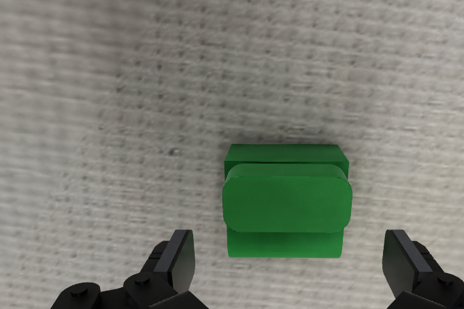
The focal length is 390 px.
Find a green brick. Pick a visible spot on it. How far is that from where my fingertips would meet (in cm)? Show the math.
Where the fingertips would meet: pixel (288, 242), depth ≈ 18.2 cm
Green brick: pixel (306, 204), depth ≈ 18.2 cm
Ahead = object depth − fingertip depth = 18.2 − 18.2 = 0.0 cm
Right of the fingertips ≈ 0.8 cm
Down from the fingertips ≈ -1.7 cm
Distance = √(ahead² + right² + down²) = √(0.0² + 0.8² + (-1.7)²) = 1.9 cm
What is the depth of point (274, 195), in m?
0.18
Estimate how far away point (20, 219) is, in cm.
24.8
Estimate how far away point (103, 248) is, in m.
0.26
